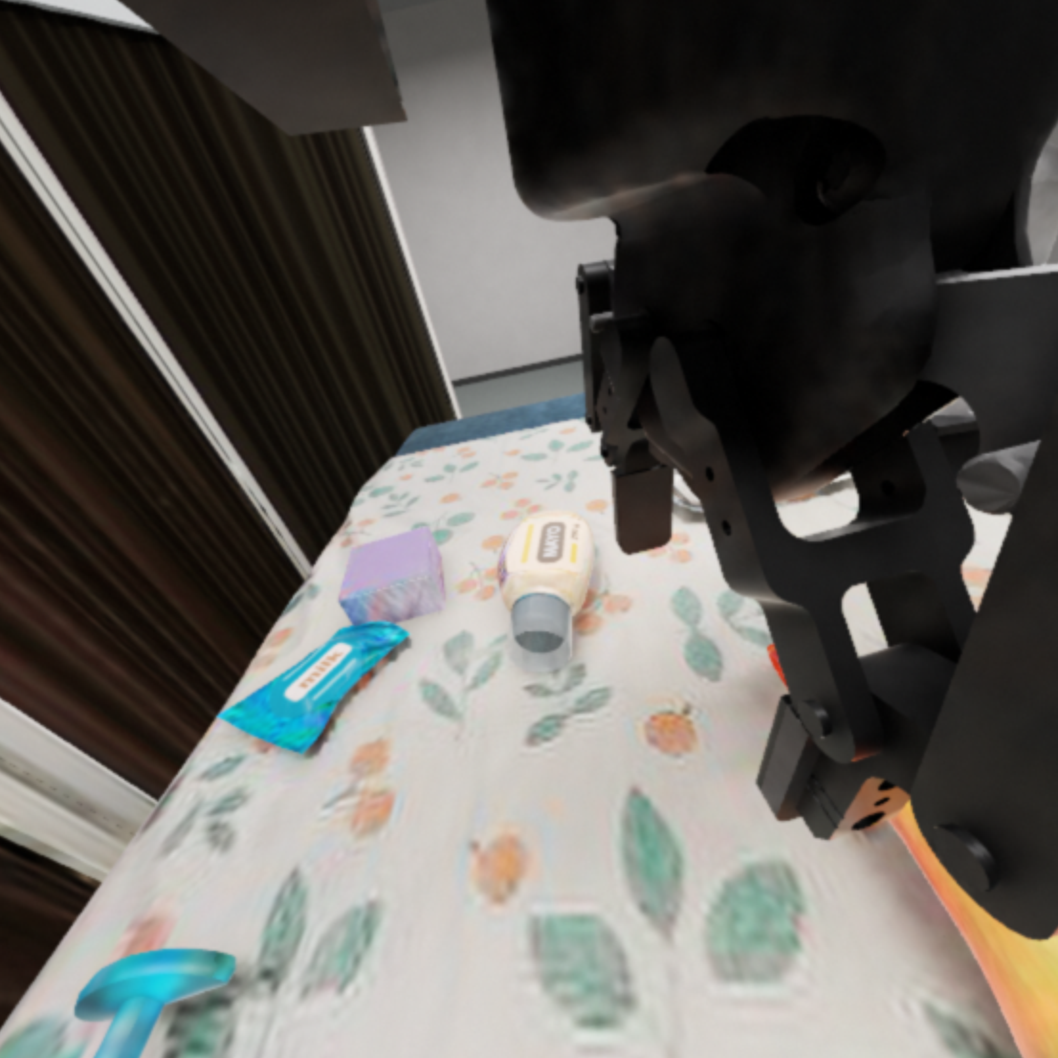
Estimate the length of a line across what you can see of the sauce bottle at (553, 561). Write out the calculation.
Physical span ≈ 7.5 cm
Edges: (499, 559), (593, 564)
Span in pixels = √((593 − 499)² + (564 − 559)²) = 94 px
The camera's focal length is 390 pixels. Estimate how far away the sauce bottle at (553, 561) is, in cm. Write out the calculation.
Depth = focal length × physical span / span in pixels = 390 × 7.5 / 94 = 31.1 cm
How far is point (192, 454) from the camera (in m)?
0.62
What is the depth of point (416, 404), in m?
1.00
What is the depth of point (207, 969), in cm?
13.8
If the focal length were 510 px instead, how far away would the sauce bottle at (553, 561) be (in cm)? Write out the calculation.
Depth = focal length × physical span / span in pixels = 510 × 7.5 / 94 = 40.7 cm
